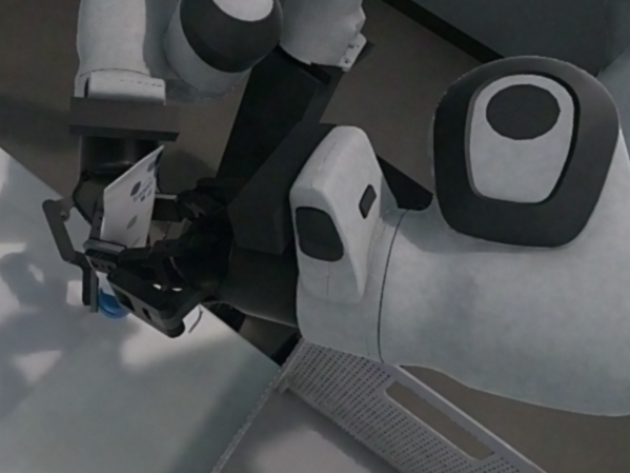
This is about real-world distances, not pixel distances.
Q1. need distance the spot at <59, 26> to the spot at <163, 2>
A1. roughly 170.6 centimetres

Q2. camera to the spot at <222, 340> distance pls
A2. 52.4 centimetres from the camera.

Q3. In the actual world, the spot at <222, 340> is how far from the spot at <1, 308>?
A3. 21.7 centimetres or so.

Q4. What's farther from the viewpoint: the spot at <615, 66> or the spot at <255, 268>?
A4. The spot at <615, 66>, it's more distant.

